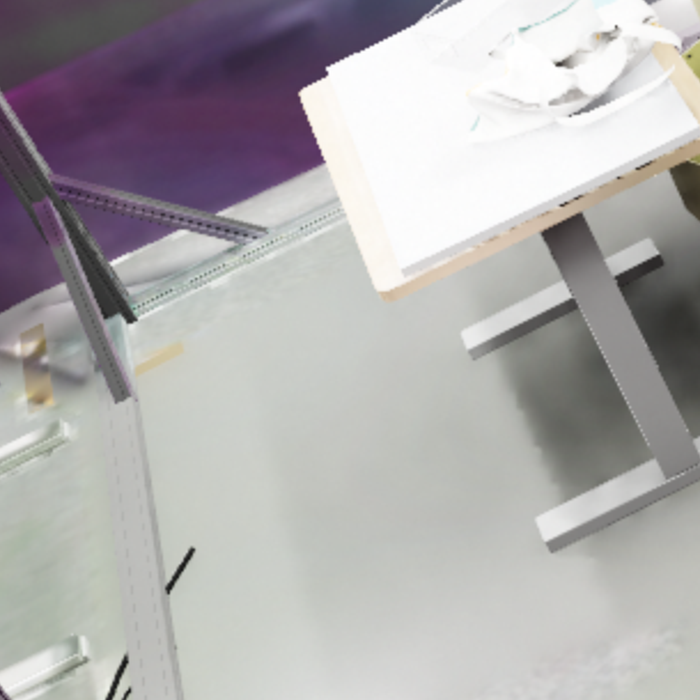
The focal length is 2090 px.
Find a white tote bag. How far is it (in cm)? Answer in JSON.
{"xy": [558, 60], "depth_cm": 344.4}
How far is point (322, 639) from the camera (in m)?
3.606
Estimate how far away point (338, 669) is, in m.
3.526
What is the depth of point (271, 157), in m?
5.009
